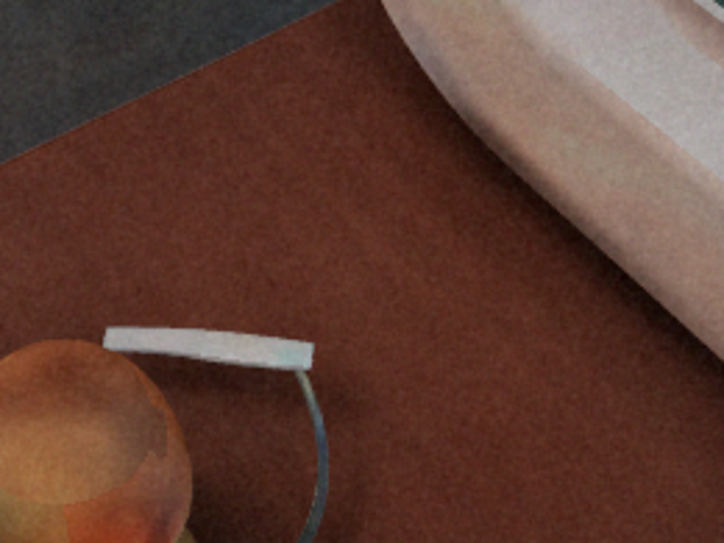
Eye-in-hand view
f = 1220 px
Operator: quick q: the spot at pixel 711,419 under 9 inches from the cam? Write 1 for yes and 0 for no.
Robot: 1
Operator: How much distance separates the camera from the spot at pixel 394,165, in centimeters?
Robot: 13.9
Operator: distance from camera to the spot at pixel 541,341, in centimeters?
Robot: 12.9
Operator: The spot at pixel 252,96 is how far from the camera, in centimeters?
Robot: 14.2
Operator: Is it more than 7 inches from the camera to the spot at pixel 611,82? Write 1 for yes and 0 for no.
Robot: 0
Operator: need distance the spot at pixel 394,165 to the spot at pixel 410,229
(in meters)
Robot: 0.009
